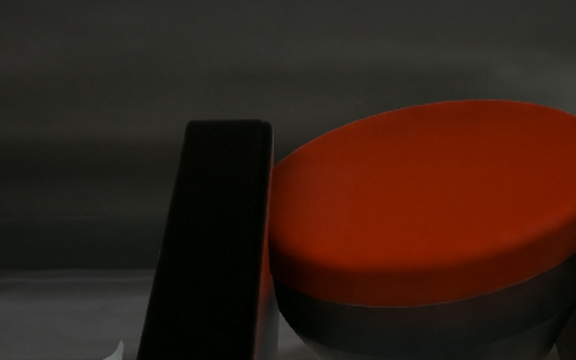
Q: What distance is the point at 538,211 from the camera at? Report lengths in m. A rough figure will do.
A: Approx. 0.07m.
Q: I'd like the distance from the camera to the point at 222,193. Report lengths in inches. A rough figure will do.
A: Approx. 3in.
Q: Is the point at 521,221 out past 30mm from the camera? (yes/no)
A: Yes.
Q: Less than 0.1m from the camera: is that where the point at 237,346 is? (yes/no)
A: Yes.
